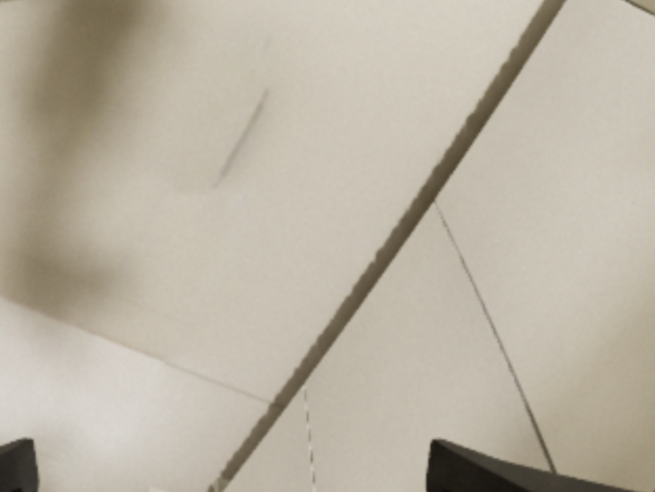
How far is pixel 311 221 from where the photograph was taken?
1.25 metres

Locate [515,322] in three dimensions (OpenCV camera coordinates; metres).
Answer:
(0.212, 0.085, 0.833)

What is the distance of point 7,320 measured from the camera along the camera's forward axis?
1.29 m

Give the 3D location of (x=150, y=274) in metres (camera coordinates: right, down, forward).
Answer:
(-0.304, 0.049, 1.275)

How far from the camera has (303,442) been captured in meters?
1.20

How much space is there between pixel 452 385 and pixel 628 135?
35.5cm

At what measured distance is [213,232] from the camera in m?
1.25

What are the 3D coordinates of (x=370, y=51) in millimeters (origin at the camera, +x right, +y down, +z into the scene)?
(68, -291, 1117)

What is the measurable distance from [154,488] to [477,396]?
94.3cm

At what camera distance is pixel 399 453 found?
0.93m

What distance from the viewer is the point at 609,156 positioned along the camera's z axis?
2.598 ft

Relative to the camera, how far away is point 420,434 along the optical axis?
90.8 cm

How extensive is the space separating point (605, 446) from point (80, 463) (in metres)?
1.19

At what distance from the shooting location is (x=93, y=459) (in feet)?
4.89

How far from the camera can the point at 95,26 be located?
1.05m
